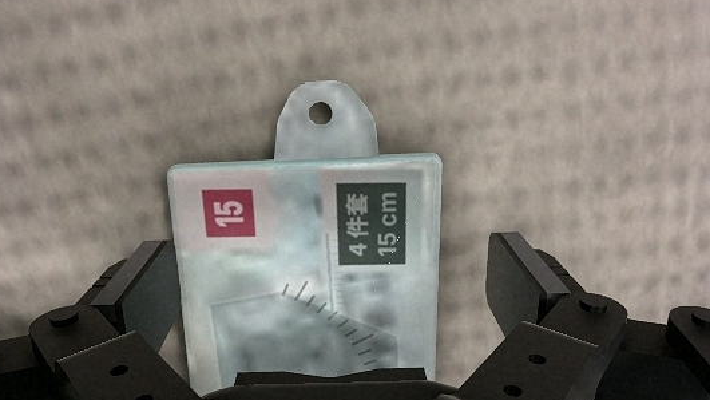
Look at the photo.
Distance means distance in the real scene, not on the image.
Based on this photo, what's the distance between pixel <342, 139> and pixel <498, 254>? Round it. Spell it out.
Five centimetres
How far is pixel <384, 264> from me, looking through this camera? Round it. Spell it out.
Sixteen centimetres
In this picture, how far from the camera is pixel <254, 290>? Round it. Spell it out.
Sixteen centimetres
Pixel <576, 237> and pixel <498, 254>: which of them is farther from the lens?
Pixel <576, 237>
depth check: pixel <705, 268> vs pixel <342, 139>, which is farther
Pixel <705, 268>
